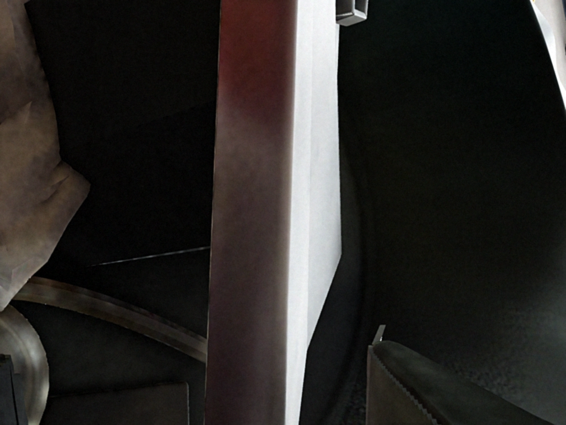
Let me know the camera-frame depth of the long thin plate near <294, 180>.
104 mm or so.

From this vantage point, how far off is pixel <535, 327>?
About 222 mm from the camera.

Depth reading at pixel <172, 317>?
Maybe 184 mm.

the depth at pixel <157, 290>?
The depth is 182 mm.

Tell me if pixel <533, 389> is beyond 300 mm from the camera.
no

